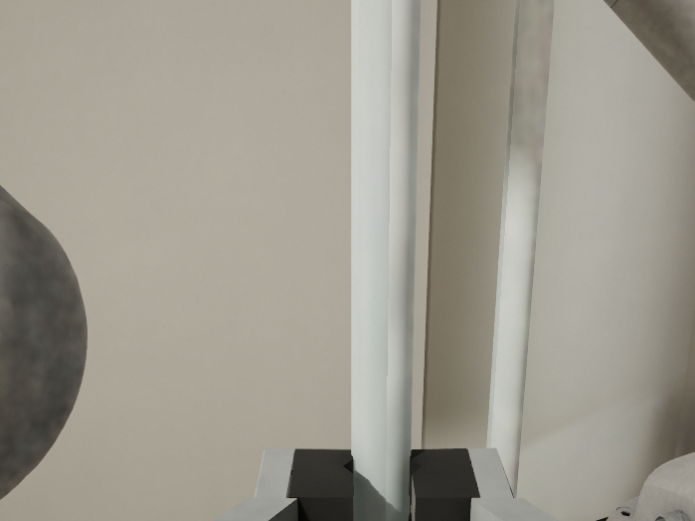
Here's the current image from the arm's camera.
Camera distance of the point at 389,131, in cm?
Around 11.4 cm.
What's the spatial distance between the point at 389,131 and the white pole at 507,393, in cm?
My estimate is 13.6 cm.
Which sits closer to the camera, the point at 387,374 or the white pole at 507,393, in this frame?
The point at 387,374, it seems.
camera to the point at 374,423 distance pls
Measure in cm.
It's roughly 12.7 cm from the lens.
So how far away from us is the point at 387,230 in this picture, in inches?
Depth: 4.7 in.
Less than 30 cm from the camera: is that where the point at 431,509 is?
yes
